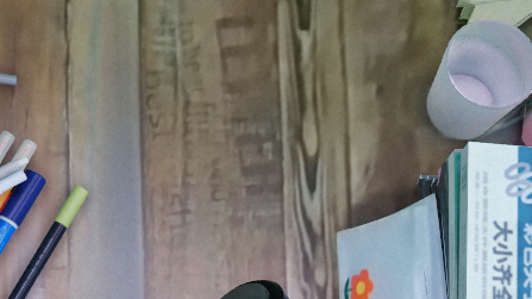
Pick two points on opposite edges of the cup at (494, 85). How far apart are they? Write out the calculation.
True size: about 7.3 cm
Edge pixels: (440, 64), (525, 98)
Size in pixels = sqrt((525 - 440)^2 + (98 - 64)^2) = 92 px
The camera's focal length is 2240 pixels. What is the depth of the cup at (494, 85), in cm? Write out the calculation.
Distance = focal length * true size / size in pixels = 2240 * 7.3 / 92 = 177.7 cm
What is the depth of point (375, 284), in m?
1.798
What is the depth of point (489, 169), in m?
1.696
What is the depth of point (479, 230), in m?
1.683
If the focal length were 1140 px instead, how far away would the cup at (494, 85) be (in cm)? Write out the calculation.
Distance = focal length * true size / size in pixels = 1140 * 7.3 / 92 = 90.5 cm
